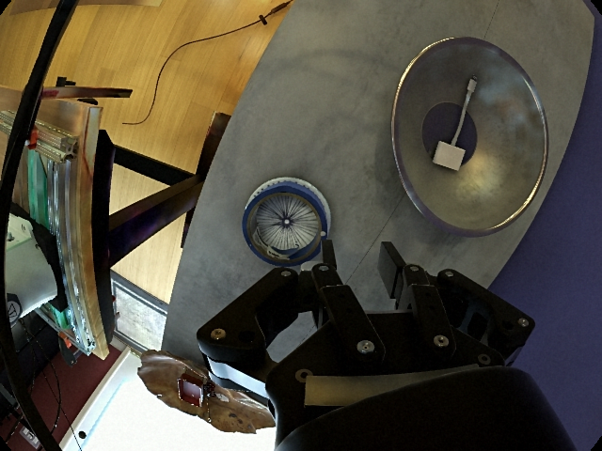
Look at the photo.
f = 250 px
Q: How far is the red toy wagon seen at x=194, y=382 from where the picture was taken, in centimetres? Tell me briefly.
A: 37.3 cm or so.
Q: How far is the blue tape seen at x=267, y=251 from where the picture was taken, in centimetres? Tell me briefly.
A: 28.5 cm or so.
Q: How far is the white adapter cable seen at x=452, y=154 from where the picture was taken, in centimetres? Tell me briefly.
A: 24.6 cm or so.
